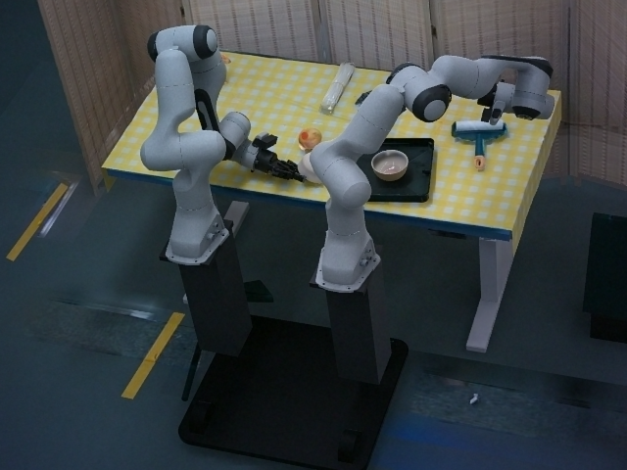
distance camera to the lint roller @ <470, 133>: 4.52 m
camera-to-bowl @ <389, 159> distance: 4.47 m
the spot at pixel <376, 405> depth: 4.62 m
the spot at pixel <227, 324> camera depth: 4.53 m
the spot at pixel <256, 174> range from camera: 4.53 m
